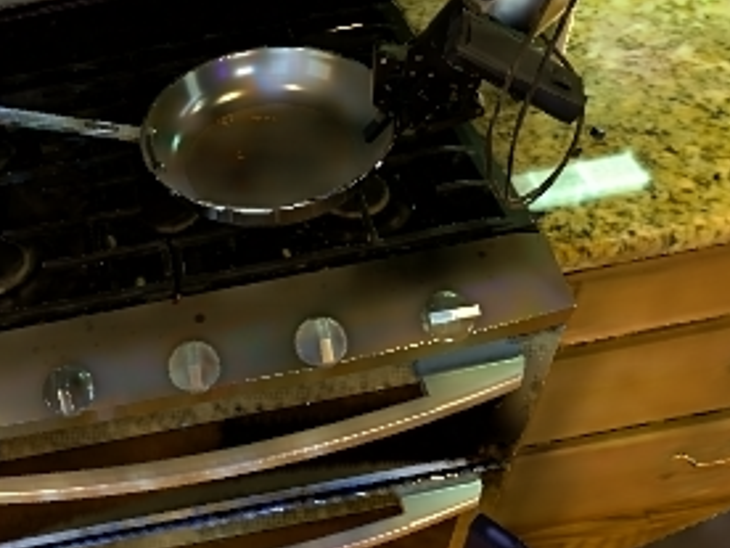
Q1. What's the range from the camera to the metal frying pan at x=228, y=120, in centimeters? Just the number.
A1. 89.2

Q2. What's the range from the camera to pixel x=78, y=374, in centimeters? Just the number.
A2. 70.9

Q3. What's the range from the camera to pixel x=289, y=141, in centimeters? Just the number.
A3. 86.9

